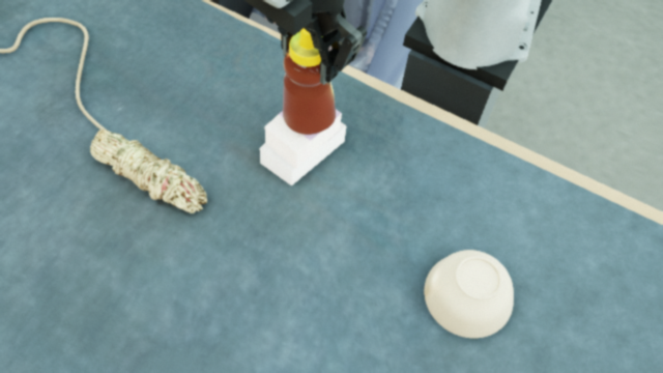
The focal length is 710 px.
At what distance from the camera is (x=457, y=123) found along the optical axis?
1051 millimetres

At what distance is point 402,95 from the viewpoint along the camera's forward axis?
1.071 metres

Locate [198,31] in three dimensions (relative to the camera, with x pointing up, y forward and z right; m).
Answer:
(0.240, 1.106, -0.206)

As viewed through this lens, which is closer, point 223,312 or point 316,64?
point 316,64

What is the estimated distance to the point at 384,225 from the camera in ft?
3.123

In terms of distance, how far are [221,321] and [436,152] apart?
38.3 cm

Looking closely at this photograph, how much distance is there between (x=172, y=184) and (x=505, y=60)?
0.529m

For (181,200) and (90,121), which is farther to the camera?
(90,121)

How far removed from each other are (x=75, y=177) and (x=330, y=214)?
0.348 meters

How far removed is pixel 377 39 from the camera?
1277 millimetres

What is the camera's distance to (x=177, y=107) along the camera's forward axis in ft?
3.381

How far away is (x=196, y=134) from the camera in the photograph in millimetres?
1009

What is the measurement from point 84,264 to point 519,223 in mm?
570

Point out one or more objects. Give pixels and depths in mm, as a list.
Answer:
- pale round container [467,306]: 850 mm
- honey bottle [301,82]: 829 mm

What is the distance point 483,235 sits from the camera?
953 mm

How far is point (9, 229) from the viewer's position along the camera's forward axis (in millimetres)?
917

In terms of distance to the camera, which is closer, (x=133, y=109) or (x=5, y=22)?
(x=133, y=109)

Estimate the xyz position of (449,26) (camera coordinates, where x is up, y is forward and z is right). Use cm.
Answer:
(23.4, 104.7, 17.2)
